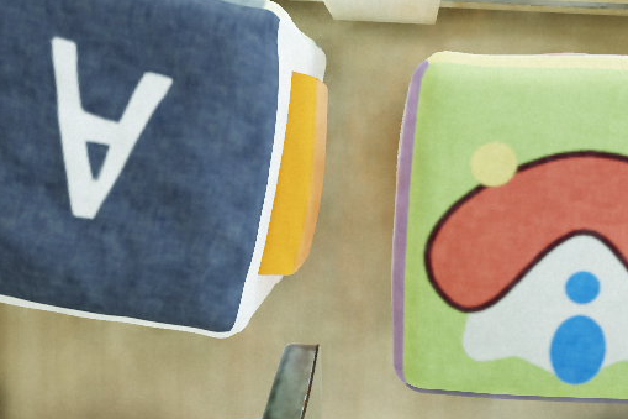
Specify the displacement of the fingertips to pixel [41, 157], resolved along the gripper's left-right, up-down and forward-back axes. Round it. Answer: Left by 11 cm, up by 4 cm, forward by 2 cm
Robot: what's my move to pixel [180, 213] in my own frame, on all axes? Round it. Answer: Left by 8 cm, up by 3 cm, forward by 2 cm
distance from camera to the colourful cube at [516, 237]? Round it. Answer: About 18 cm
